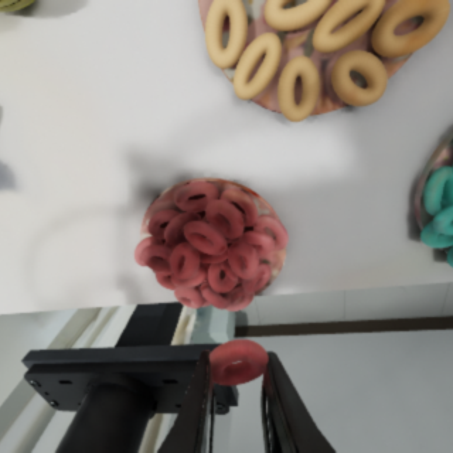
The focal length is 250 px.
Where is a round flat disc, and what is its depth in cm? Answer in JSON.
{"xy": [167, 200], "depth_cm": 15.6}
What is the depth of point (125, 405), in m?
0.208
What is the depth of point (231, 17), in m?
0.103
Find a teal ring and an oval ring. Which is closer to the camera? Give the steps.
Teal ring: pixel (438, 184), depth ~ 12.5 cm
Oval ring: pixel (227, 6), depth ~ 10.1 cm
Depths: 10.1 < 12.5
Closer: oval ring
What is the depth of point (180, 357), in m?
0.218
